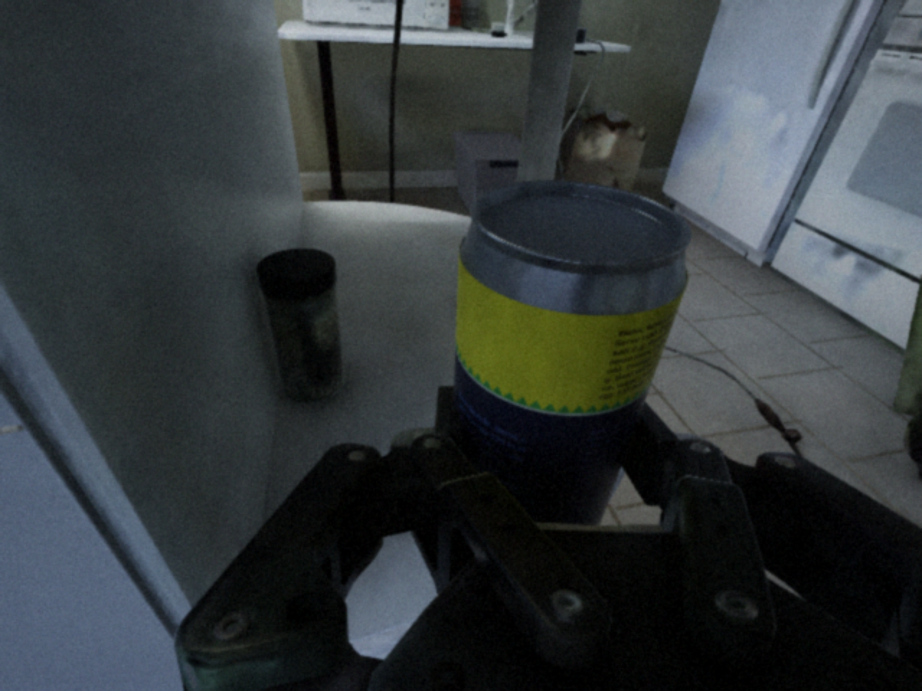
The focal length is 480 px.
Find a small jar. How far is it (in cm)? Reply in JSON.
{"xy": [300, 326], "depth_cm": 27.8}
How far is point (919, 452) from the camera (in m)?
1.03
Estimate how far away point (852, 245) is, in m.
1.62
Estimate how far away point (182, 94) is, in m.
0.18
